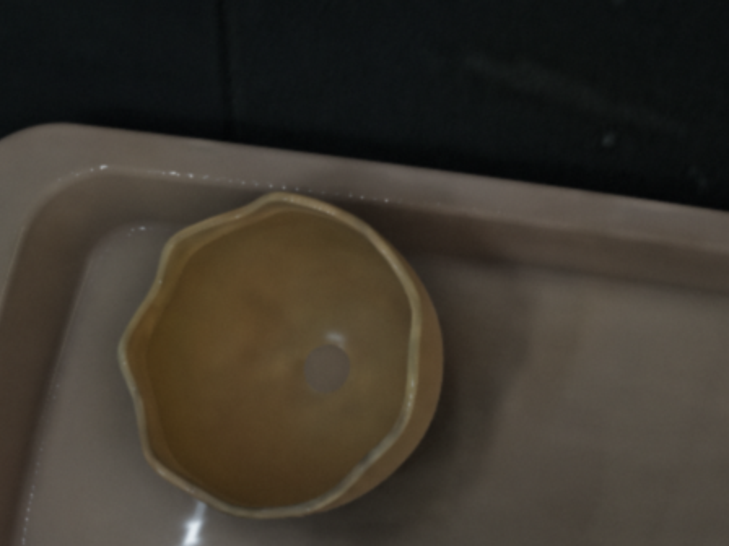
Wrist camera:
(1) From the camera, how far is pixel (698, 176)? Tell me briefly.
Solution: Estimated at 5.9 in.
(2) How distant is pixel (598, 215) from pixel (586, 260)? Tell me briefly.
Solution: Roughly 0.3 in.
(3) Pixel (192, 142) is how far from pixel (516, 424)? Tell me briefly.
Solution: Around 2.6 in.
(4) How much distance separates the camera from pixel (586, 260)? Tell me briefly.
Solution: Maybe 5.7 in.
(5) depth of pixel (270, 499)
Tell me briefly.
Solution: The depth is 5.2 in.
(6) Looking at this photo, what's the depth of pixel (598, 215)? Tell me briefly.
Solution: About 5.5 in.
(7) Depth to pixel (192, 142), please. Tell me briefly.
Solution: Depth: 5.9 in.
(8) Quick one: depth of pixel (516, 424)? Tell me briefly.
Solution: Depth: 5.8 in.
